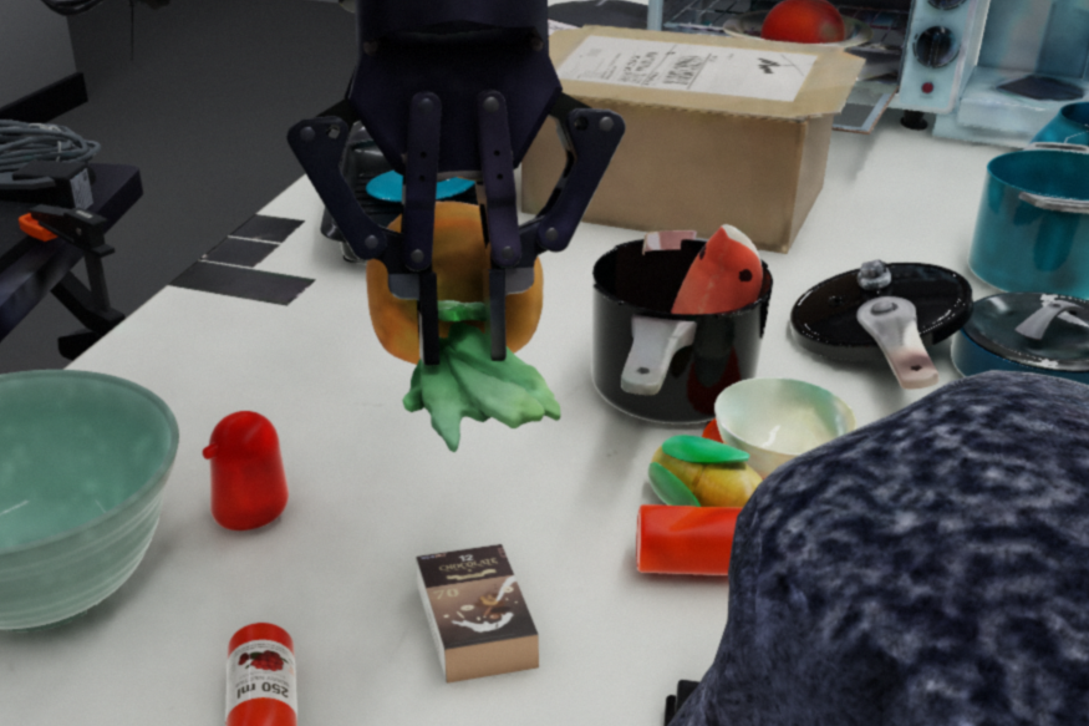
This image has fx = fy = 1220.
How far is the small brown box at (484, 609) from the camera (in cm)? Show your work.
Physical size ≈ 4.9 cm
Edge pixels: (429, 626), (523, 598)
Size in the image = sqrt((523 - 429)^2 + (626 - 598)^2) = 98 px
Distance from the camera = focal length * physical size / size in the image = 1220 * 4.9 / 98 = 61.0 cm
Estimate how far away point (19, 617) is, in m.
0.59
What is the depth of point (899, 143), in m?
1.21
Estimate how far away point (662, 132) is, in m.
0.98
